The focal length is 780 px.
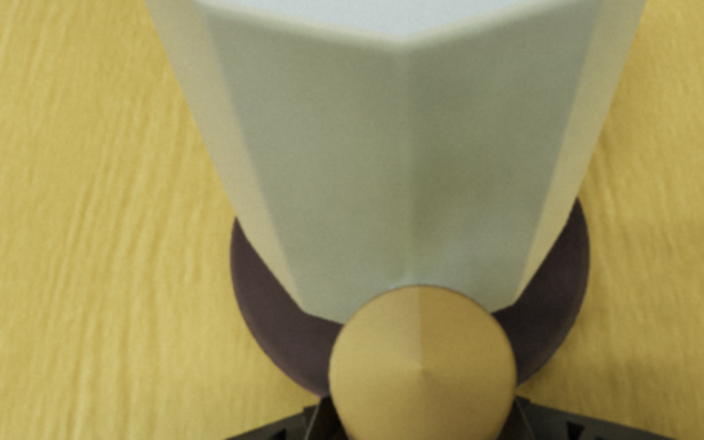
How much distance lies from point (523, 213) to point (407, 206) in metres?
0.027

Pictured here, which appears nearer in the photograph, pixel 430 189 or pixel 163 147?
pixel 430 189

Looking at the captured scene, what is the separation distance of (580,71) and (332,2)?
0.036 metres

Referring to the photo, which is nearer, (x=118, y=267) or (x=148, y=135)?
(x=118, y=267)

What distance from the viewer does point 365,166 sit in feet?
0.373

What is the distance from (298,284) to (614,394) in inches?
3.54

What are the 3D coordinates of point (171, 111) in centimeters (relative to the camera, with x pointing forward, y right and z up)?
(24.9, -5.8, 3.5)

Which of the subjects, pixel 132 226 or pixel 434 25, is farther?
pixel 132 226

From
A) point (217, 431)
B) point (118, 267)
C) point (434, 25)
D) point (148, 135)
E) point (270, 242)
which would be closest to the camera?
point (434, 25)

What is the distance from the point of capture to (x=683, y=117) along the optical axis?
9.22 inches

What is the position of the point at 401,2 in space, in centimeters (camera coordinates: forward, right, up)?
(9.1, 0.6, 2.6)

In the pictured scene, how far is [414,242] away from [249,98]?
0.041 metres

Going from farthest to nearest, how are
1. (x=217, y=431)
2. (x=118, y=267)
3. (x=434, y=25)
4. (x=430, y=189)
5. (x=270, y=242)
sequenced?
1. (x=118, y=267)
2. (x=217, y=431)
3. (x=270, y=242)
4. (x=430, y=189)
5. (x=434, y=25)

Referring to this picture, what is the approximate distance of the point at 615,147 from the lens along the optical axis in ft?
0.758

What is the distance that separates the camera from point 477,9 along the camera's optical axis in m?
0.089

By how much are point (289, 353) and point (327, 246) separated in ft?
0.231

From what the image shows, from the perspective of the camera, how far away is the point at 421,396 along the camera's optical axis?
0.092 metres

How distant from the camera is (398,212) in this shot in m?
0.123

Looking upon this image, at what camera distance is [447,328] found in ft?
0.313

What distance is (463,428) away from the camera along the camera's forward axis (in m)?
0.090

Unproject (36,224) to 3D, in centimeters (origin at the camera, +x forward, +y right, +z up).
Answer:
(23.4, -9.3, -0.1)

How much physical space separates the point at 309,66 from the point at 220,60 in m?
0.013

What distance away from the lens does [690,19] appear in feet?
0.824
